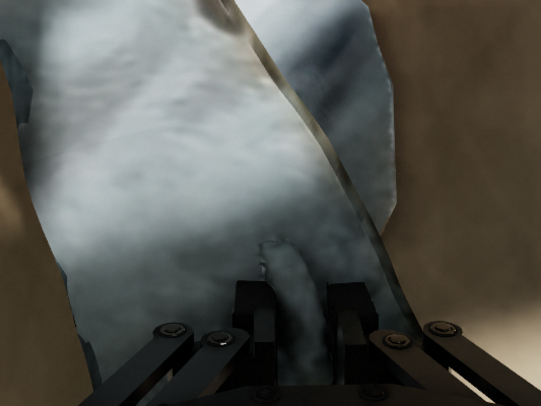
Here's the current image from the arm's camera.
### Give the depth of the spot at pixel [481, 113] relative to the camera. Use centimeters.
The spot at pixel [481, 113] sits about 26.7 cm away.

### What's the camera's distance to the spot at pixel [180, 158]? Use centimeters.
The spot at pixel [180, 158] sits about 16.6 cm away.

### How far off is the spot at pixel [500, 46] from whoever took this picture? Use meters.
0.266 m from the camera.

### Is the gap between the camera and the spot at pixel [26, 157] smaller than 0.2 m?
yes

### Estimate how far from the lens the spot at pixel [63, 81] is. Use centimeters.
Maybe 16.8 cm.

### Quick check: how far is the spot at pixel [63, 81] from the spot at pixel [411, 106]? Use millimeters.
I'd say 140 mm.

